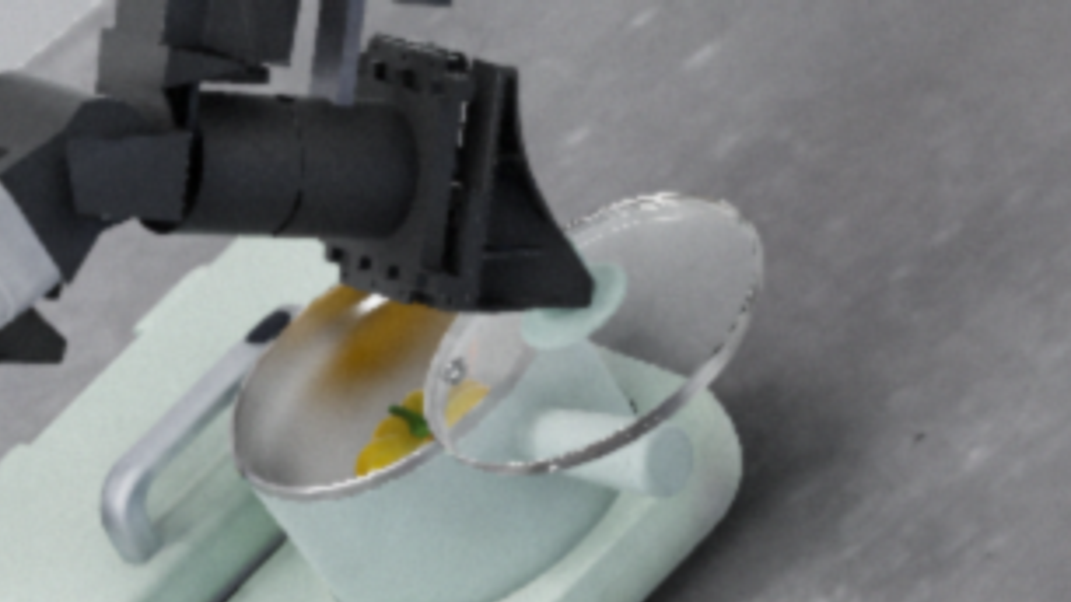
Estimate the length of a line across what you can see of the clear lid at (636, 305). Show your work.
Actual size: about 15.6 cm
Endpoints: (453, 458), (745, 216)
Size in pixels = sqrt((745 - 453)^2 + (458 - 216)^2) = 379 px
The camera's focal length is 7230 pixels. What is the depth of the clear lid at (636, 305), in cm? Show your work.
Depth = focal length * actual size / size in pixels = 7230 * 15.6 / 379 = 297.6 cm
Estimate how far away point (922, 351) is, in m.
3.182
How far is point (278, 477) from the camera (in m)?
3.172
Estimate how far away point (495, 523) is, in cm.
309.5
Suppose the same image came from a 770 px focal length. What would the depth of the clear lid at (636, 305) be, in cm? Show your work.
Depth = focal length * actual size / size in pixels = 770 * 15.6 / 379 = 31.7 cm
